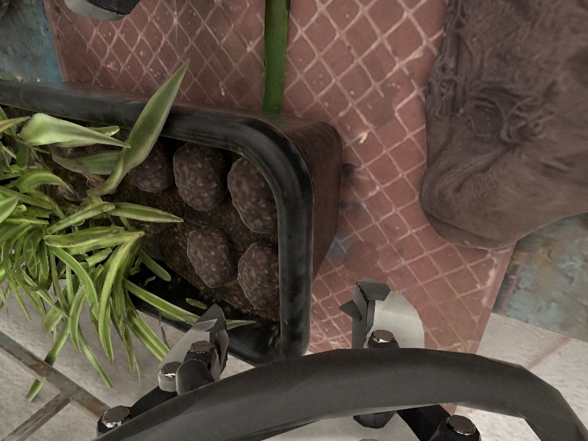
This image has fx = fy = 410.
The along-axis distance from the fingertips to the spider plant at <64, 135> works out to 2.5 inches.
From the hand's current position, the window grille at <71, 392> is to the left.
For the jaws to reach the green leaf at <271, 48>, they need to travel 0.5 inches to the left, 5.8 inches up and 7.4 inches forward.
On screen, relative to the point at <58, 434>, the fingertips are higher.
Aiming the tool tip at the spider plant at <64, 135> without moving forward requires 5.0 inches to the left and 3.3 inches up.
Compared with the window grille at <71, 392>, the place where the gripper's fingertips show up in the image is higher.
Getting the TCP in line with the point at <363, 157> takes 2.5 inches to the right and 2.4 inches up.
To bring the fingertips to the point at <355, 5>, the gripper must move 1.9 inches to the right, 6.7 inches up and 6.0 inches forward.
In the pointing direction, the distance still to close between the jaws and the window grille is 5.4 inches.
